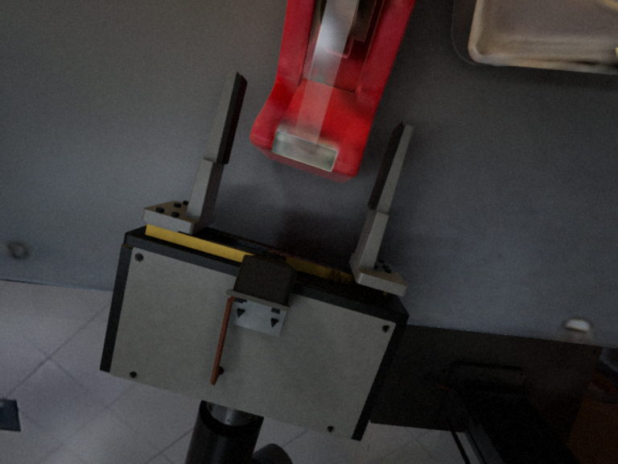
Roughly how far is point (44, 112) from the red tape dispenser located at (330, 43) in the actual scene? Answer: 21.4 cm
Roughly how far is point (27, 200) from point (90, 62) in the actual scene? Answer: 11.2 cm
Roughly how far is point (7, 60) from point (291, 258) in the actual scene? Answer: 23.3 cm
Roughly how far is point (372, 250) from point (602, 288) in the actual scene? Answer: 20.1 cm
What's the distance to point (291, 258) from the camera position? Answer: 17.5 cm
